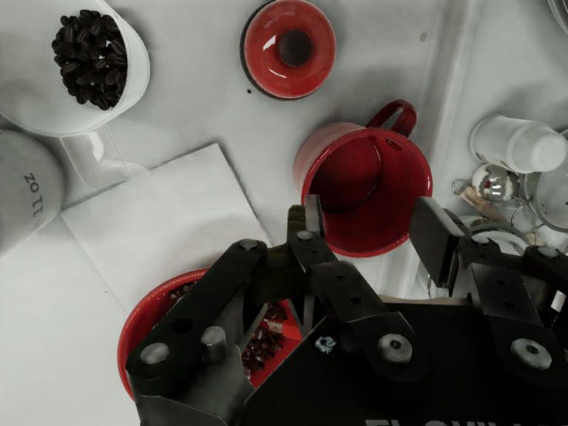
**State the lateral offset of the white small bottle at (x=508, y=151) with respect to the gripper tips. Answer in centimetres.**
Approximately 13.2 cm to the right.

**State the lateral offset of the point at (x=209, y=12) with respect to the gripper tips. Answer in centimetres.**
Approximately 9.4 cm to the left.

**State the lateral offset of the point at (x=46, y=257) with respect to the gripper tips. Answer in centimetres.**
Approximately 24.0 cm to the left.

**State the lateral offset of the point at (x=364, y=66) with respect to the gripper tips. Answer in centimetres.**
Approximately 2.4 cm to the right.

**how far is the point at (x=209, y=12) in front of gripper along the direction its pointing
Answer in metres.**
It's 0.153 m.

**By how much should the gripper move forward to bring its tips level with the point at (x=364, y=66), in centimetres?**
Approx. 16.7 cm.

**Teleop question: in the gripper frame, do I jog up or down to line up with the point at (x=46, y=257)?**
Go down.

